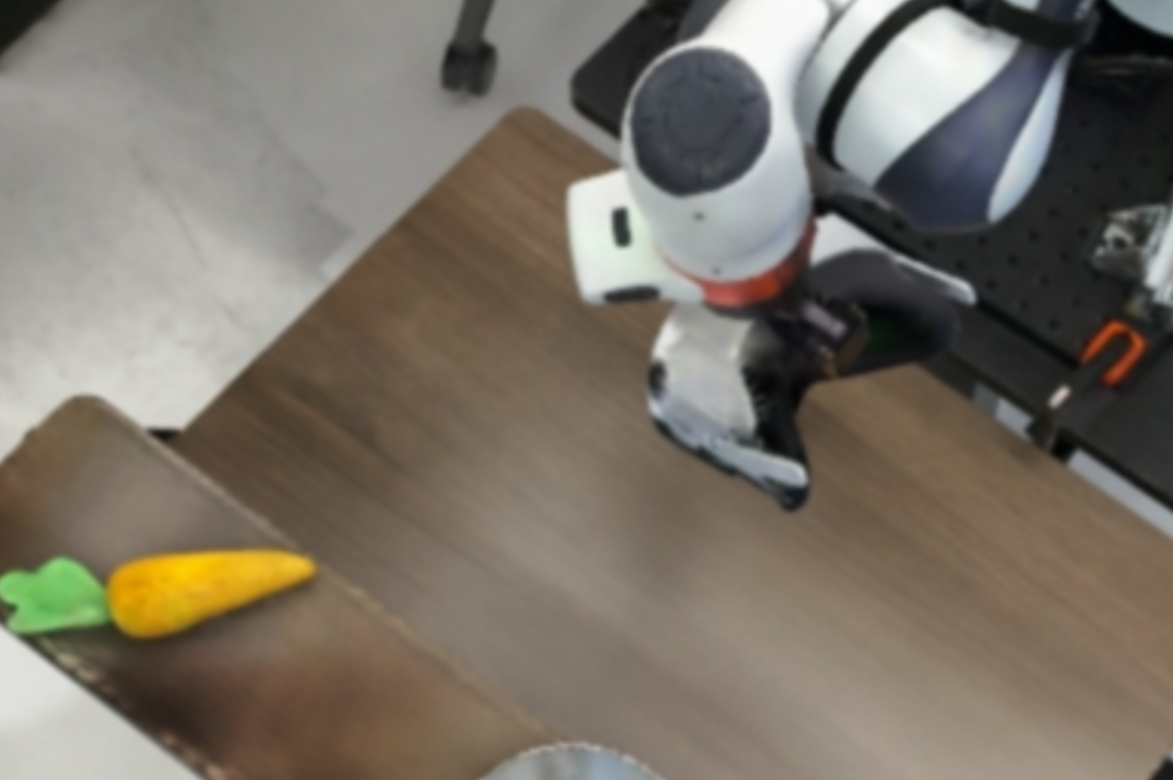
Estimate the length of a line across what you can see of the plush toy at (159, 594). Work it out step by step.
Actual size ~ 15.1 cm
Endpoints: (6, 601), (279, 590)
Size in the image = sqrt((279 - 6)**2 + (601 - 590)**2) = 273 px
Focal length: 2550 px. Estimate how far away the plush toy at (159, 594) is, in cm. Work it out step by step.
Distance from the camera = focal length * actual size / size in the image = 2550 * 15.1 / 273 = 141.0 cm
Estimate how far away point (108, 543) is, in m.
1.460
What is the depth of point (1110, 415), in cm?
169.8
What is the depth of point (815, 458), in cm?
167.2
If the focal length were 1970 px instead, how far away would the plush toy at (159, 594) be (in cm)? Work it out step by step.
Distance from the camera = focal length * actual size / size in the image = 1970 * 15.1 / 273 = 109.0 cm
